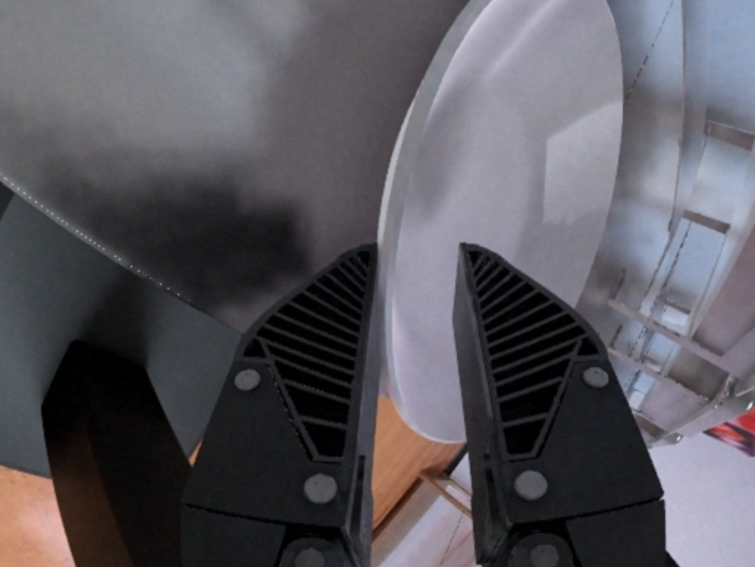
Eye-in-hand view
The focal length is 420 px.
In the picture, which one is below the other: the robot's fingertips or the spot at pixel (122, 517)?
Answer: the spot at pixel (122, 517)
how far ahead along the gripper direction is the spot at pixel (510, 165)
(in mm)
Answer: 66 mm
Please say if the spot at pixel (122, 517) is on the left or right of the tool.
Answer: left
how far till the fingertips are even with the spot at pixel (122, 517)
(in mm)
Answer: 6 mm
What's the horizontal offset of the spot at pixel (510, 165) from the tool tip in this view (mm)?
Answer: right by 38 mm
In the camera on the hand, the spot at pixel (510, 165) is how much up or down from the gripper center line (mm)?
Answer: up by 9 mm
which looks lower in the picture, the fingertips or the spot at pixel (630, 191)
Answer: the fingertips
